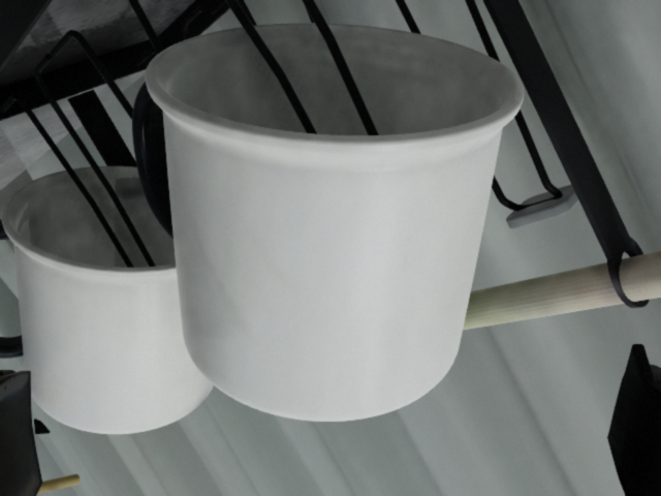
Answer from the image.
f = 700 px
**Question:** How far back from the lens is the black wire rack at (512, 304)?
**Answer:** 233 millimetres

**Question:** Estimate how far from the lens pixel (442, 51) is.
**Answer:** 208 millimetres

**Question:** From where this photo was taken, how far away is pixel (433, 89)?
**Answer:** 213 millimetres

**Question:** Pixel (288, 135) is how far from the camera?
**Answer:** 141 millimetres

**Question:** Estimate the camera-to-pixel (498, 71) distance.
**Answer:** 188 millimetres

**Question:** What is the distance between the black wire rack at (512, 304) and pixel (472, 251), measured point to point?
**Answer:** 58 millimetres

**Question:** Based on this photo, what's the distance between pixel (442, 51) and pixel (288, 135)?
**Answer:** 86 millimetres

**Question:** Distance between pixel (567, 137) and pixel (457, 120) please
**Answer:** 32 millimetres

